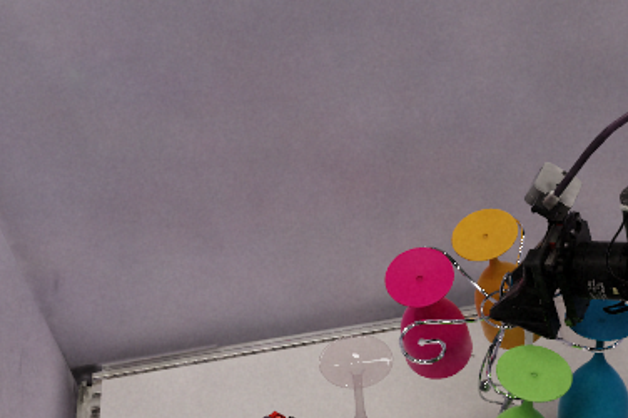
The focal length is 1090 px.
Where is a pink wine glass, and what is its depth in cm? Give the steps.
Position in the image: (415, 268)
Edges: (389, 294), (454, 280)
Span in pixels = √((454 - 389)² + (294 - 280)²) = 66 px
Actual span ≈ 7.2 cm
Depth = focal length · actual span / span in pixels = 1090 · 7.2 / 66 = 118.9 cm
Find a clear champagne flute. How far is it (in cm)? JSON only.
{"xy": [361, 355], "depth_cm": 103.4}
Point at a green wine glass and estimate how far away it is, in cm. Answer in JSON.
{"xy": [528, 368], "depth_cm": 109.3}
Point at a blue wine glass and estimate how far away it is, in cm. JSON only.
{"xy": [592, 403], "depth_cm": 115.3}
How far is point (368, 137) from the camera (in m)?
1.392
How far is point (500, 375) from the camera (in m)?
1.079
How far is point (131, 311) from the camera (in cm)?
155.2
